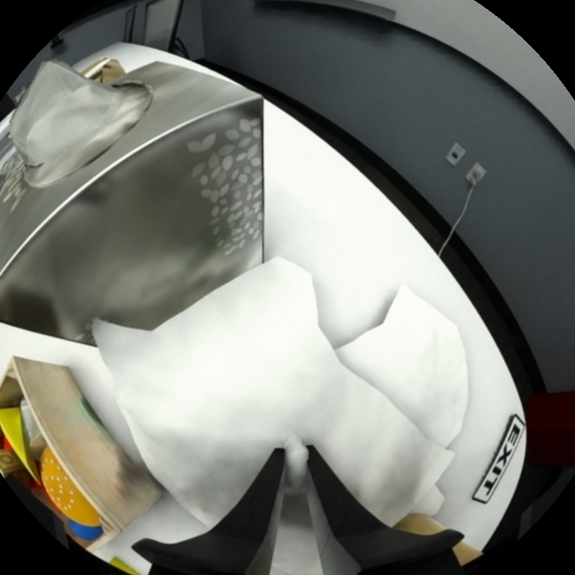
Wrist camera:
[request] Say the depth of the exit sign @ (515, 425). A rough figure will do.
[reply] I'd say 0.13 m.
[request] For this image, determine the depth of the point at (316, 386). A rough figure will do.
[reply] The depth is 0.10 m.
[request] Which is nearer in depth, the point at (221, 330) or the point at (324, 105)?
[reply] The point at (221, 330) is nearer.
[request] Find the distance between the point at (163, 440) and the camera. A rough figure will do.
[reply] The camera is 0.09 m from the point at (163, 440).
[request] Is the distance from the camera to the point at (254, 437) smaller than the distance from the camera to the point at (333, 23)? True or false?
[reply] true
